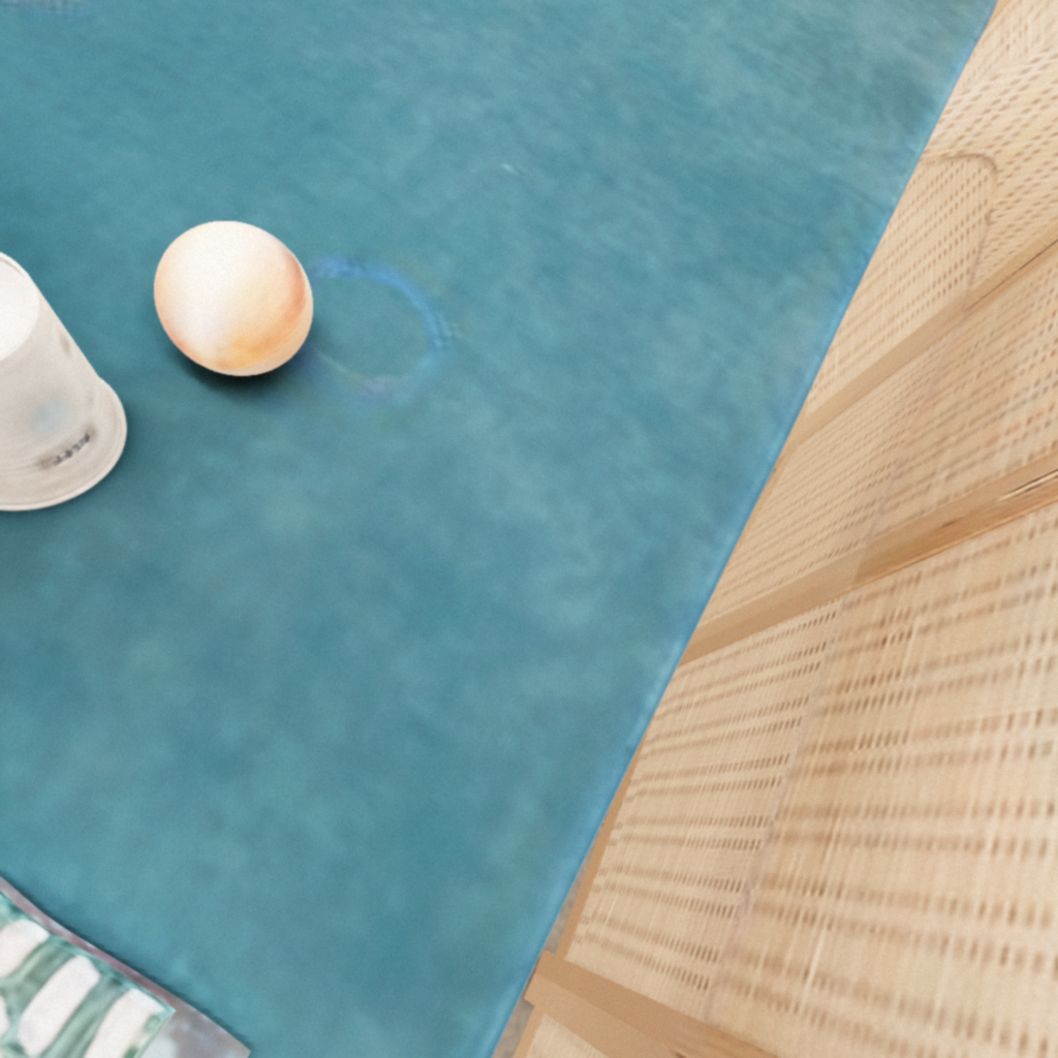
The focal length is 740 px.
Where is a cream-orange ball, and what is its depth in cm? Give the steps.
Position in the image: (213, 281)
Edge pixels: (200, 364), (266, 232)
Span in pixels = √((266 - 200)² + (364 - 232)²) = 148 px
Physical span ≈ 6.2 cm
Distance = focal length · physical span / span in pixels = 740 · 6.2 / 148 = 31.0 cm
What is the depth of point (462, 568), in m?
0.34
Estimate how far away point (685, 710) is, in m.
0.95
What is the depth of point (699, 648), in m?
1.00
